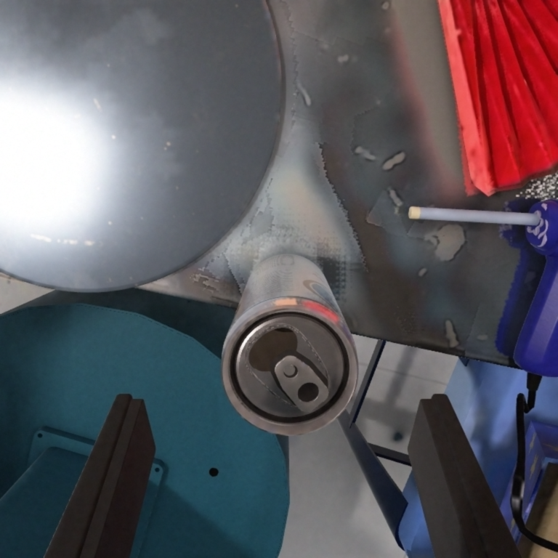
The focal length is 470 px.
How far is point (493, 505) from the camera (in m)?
0.098
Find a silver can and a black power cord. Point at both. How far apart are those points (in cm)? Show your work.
Silver can: at (308, 332), depth ≈ 17.4 cm
Black power cord: at (516, 505), depth ≈ 26.6 cm
Difference in the image plane ≈ 16.5 cm
Depth difference = 26.6 - 17.4 = 9.2 cm
Straight-line distance = sqrt(difference in the image plane^2 + depth difference^2) = sqrt(16.5^2 + 9.2^2) = 18.9 cm
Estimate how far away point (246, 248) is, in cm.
30.0
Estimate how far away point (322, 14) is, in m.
0.273
